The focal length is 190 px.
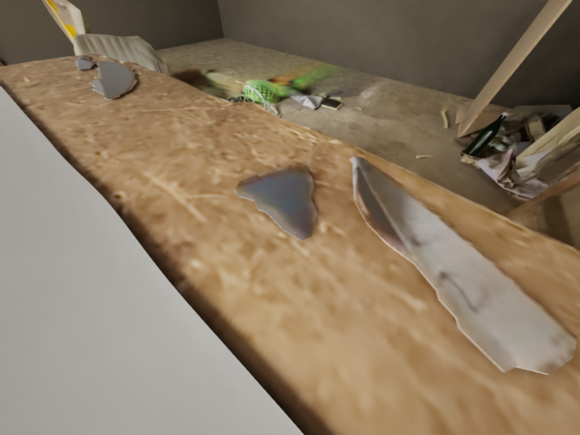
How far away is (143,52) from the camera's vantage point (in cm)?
127.3

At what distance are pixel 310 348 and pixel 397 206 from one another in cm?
7.7

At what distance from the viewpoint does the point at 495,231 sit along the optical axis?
0.091 m

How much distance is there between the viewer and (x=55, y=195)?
9.1 centimetres

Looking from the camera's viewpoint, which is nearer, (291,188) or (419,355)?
(419,355)

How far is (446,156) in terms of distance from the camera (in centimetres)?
137.5

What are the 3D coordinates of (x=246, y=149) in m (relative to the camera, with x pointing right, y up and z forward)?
(-0.029, 0.045, 0.124)

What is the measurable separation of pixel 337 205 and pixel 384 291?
4.4 centimetres

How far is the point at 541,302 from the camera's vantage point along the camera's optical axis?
0.072 metres

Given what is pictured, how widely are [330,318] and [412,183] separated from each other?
0.091 metres

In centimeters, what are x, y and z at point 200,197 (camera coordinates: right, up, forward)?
(-4.7, 1.0, 9.7)

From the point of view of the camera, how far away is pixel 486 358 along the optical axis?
0.060 metres

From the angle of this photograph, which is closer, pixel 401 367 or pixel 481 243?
pixel 401 367

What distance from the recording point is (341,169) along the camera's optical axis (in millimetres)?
115

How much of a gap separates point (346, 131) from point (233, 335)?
1.735 m

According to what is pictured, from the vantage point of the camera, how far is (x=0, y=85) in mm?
164

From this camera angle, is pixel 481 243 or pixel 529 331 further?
pixel 481 243
